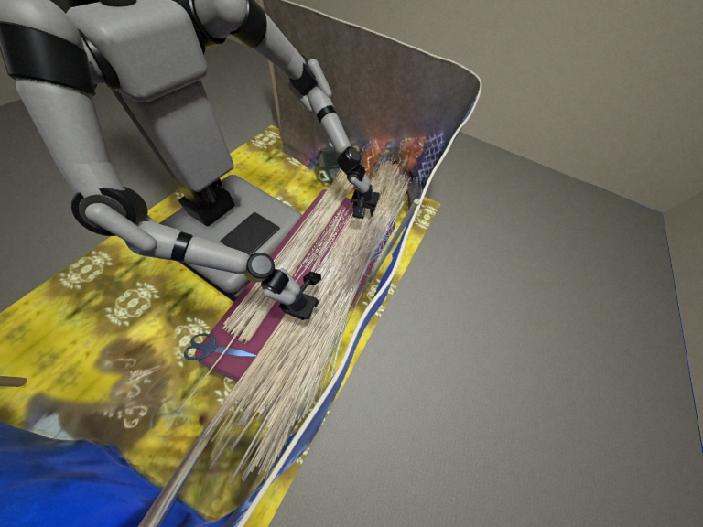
Prompt: Of the surface at (533, 428) and the surface at (442, 36), which is a longer way from the camera?
(1) the surface at (442, 36)
(2) the surface at (533, 428)
Response: (1)

Prompt: how far away is the surface at (458, 19) from the camera in this shot
(1) 1.46 m
(2) 0.69 m
Response: (1)

Prompt: Which is farther out, the surface at (601, 399) or the surface at (665, 103)?
(1) the surface at (665, 103)
(2) the surface at (601, 399)
Response: (1)

Prompt: Give me the depth of the surface at (606, 252).
(1) 1.42 m
(2) 5.20 m
(3) 2.71 m
(4) 0.74 m
Response: (1)

Prompt: please estimate depth for the surface at (210, 28)
(1) 1.05 m
(2) 2.01 m
(3) 0.55 m
Response: (3)

Prompt: Taking depth into account, what's the distance between the surface at (458, 19) and the surface at (665, 103)?
(1) 3.48 m
(2) 1.23 m
(3) 5.86 m
(4) 2.07 m
Response: (2)

